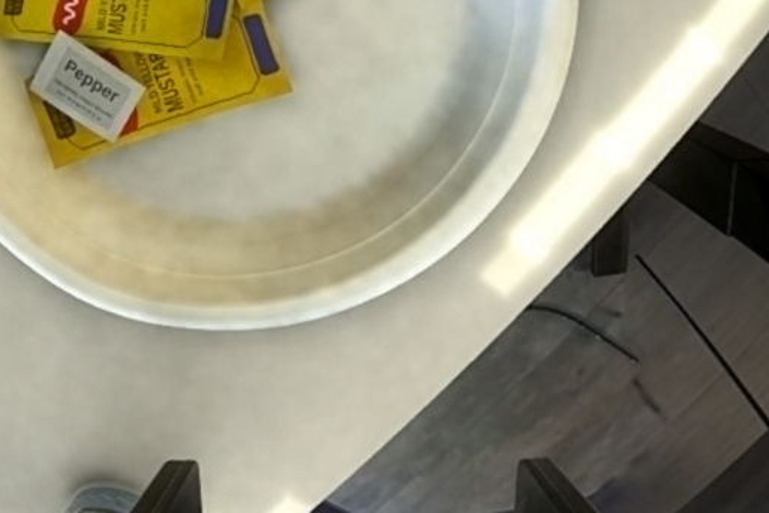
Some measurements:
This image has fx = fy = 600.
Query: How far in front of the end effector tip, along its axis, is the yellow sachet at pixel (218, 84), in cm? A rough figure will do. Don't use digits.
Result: nine centimetres
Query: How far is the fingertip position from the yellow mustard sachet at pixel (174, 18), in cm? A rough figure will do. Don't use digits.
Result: sixteen centimetres
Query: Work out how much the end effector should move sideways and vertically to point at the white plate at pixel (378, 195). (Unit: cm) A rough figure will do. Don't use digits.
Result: one centimetre right, six centimetres up
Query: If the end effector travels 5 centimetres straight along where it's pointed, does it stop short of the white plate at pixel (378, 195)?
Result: yes
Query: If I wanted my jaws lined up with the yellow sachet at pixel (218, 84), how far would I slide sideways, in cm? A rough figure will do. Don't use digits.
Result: four centimetres left
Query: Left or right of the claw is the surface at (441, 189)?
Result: right
